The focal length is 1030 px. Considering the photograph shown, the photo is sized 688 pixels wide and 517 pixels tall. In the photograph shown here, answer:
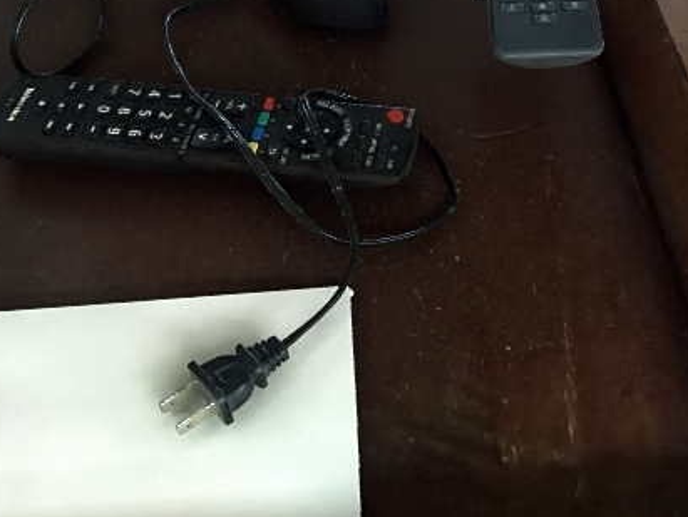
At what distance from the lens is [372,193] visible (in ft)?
1.606

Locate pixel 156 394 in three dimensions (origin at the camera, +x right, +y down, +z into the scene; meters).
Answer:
(-0.074, 0.054, 0.410)

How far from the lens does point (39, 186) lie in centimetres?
51.0

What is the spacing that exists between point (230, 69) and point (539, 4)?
19.2 cm

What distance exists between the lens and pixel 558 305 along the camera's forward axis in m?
0.435

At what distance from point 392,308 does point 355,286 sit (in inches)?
0.81

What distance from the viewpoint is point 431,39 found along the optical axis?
1.867 ft

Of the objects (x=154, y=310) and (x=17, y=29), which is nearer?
(x=154, y=310)

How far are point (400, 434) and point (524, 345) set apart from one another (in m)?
0.066

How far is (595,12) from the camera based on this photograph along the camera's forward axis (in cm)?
43.2

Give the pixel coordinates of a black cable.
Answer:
(253, 367)

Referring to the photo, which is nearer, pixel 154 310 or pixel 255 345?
pixel 255 345

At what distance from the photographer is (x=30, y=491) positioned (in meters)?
0.384

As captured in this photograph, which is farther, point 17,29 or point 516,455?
point 17,29

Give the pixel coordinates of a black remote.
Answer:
(164,131)

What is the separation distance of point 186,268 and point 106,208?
6.0 centimetres

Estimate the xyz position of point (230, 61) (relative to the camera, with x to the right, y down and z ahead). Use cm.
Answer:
(-6.2, -10.9, 56.8)

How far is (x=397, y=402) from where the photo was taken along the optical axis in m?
0.408

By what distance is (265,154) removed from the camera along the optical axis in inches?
18.71
